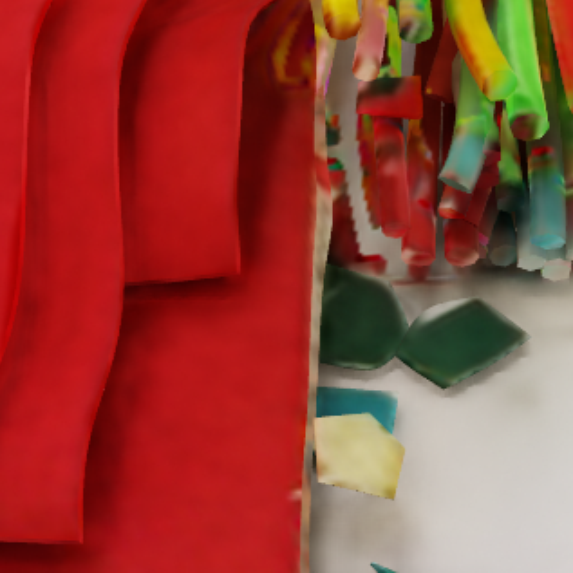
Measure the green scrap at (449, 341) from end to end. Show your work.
True size: about 2.1 cm
Edge pixels: (406, 366), (502, 313)
Size in the image = sqrt((502 - 406)^2 + (366 - 313)^2) = 110 px
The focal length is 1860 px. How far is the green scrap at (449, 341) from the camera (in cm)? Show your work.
Depth = focal length * true size / size in the image = 1860 * 2.1 / 110 = 35.5 cm
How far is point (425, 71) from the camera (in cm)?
37.9
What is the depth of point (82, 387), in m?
0.332
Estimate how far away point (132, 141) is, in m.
0.364
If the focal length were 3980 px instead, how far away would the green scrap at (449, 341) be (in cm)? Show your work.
Depth = focal length * true size / size in the image = 3980 * 2.1 / 110 = 76.0 cm
